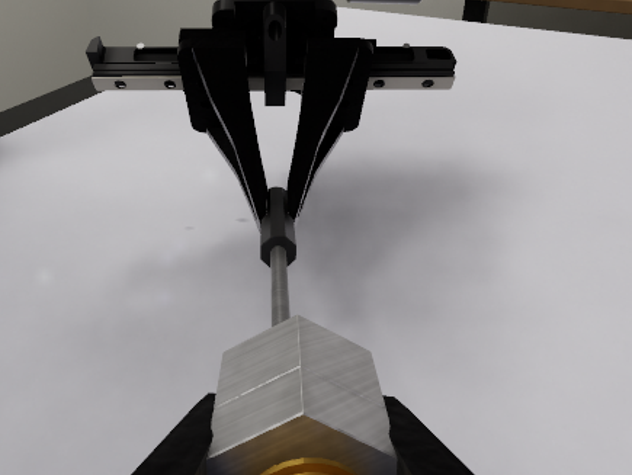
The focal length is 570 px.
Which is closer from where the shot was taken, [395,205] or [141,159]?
[395,205]

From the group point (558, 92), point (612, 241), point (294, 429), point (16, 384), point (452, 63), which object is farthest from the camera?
point (558, 92)

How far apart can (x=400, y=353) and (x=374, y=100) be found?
0.906ft

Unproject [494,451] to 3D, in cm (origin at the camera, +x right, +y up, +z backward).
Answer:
(5.9, -7.0, -19.6)

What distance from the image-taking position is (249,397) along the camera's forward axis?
0.362ft

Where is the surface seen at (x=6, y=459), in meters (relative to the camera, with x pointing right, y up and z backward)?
(-0.100, -0.072, -0.185)

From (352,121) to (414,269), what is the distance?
0.079m

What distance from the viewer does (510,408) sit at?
0.211 m

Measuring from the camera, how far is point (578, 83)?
1.652ft

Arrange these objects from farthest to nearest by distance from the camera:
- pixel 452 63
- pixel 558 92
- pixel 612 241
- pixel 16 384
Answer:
1. pixel 558 92
2. pixel 612 241
3. pixel 452 63
4. pixel 16 384

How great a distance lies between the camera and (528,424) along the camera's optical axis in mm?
206

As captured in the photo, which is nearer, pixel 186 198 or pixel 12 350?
pixel 12 350

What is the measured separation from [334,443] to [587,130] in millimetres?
389

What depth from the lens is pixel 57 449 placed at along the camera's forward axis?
7.42 inches

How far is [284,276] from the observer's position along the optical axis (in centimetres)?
18.5

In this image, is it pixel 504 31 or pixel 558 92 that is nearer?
pixel 558 92

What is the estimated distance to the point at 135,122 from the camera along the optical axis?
41.0 cm

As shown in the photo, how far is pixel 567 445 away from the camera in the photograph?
0.655 ft

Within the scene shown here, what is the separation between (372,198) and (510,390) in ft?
0.466

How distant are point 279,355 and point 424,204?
224 millimetres

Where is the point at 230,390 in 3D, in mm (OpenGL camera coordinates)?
(-17, -30, -116)

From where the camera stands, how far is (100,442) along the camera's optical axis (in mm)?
192

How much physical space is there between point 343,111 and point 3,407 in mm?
190
